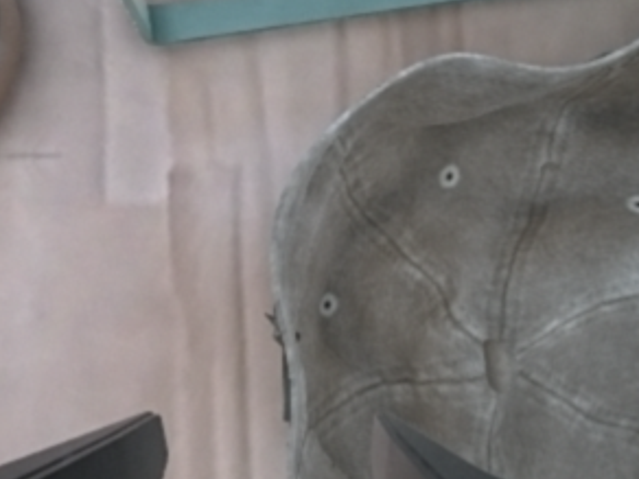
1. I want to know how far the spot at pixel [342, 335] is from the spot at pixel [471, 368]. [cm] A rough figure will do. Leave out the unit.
5
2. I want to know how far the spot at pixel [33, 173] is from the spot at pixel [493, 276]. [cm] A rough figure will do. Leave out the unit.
16
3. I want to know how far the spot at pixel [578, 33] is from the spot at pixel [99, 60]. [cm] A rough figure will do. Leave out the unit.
19
